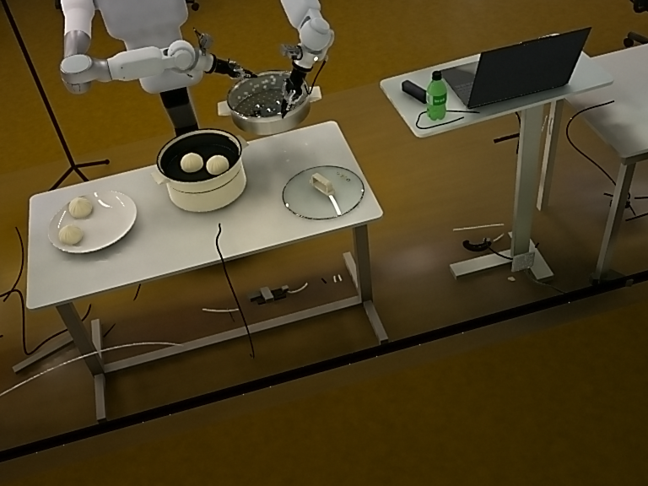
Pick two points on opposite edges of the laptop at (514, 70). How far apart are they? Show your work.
Real span ~ 42.5 cm
Edge pixels: (450, 87), (580, 54)
Apparent span = sqrt((580 - 450)**2 + (87 - 54)**2) = 134 px
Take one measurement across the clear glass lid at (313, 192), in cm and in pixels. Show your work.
Real span ~ 28.3 cm
Edge pixels: (282, 192), (363, 192)
Apparent span = 363 - 282 = 81 px
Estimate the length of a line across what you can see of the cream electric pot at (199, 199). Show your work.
Real span ~ 27.1 cm
Edge pixels: (172, 201), (246, 180)
Apparent span = sqrt((246 - 172)**2 + (201 - 180)**2) = 77 px
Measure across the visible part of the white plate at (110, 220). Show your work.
Real span ~ 31.1 cm
Edge pixels: (51, 242), (133, 201)
Apparent span = sqrt((133 - 51)**2 + (242 - 201)**2) = 92 px
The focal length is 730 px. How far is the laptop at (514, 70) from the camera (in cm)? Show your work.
Distance from the camera = focal length * real span / apparent span = 730 * 42.5 / 134 = 231.5 cm
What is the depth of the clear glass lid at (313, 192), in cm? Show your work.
Distance from the camera = focal length * real span / apparent span = 730 * 28.3 / 81 = 255.0 cm
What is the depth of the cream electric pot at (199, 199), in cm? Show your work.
Distance from the camera = focal length * real span / apparent span = 730 * 27.1 / 77 = 256.9 cm
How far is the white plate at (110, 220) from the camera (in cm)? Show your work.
Distance from the camera = focal length * real span / apparent span = 730 * 31.1 / 92 = 246.8 cm
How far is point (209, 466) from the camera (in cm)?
267.3
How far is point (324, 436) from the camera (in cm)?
270.1
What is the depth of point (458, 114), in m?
2.437
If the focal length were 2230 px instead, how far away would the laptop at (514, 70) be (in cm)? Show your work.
Distance from the camera = focal length * real span / apparent span = 2230 * 42.5 / 134 = 707.3 cm
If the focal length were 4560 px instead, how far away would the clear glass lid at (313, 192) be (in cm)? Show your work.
Distance from the camera = focal length * real span / apparent span = 4560 * 28.3 / 81 = 1593.2 cm
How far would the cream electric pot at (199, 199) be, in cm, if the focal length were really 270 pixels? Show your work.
Distance from the camera = focal length * real span / apparent span = 270 * 27.1 / 77 = 95.0 cm
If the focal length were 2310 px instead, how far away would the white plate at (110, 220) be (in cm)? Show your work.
Distance from the camera = focal length * real span / apparent span = 2310 * 31.1 / 92 = 780.9 cm
